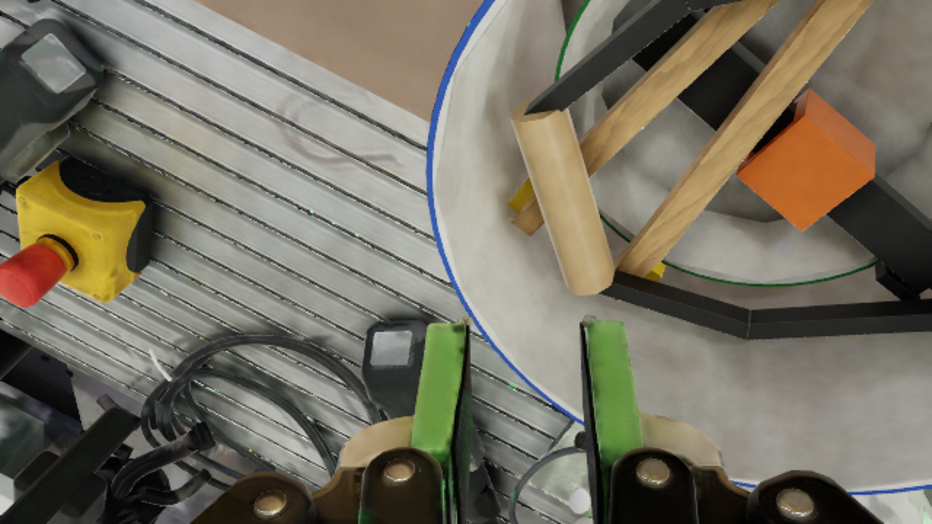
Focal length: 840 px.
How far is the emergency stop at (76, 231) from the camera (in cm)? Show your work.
Real span ~ 9.2 cm
Edge pixels: (73, 289), (80, 160)
Span in the image = sqrt((80 - 73)**2 + (289 - 160)**2) = 129 px
Distance = focal length * real span / span in the image = 840 * 9.2 / 129 = 59.9 cm
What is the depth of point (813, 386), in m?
0.238
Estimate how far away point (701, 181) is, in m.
0.206
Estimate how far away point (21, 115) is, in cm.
52.8
